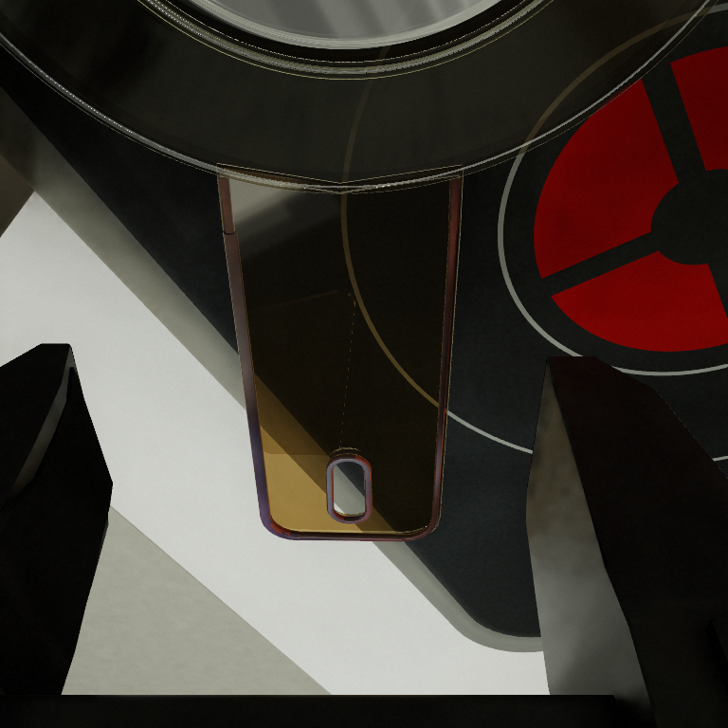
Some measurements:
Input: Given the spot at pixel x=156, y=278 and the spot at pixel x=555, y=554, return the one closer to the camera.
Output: Of the spot at pixel x=156, y=278 and the spot at pixel x=555, y=554, the camera is closer to the spot at pixel x=555, y=554.
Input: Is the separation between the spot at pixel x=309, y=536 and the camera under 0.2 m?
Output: Yes.
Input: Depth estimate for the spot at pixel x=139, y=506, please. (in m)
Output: From the lens, the spot at pixel x=139, y=506 is about 0.171 m away.
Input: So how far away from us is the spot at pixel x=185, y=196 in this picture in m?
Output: The spot at pixel x=185, y=196 has a depth from the camera of 0.117 m.
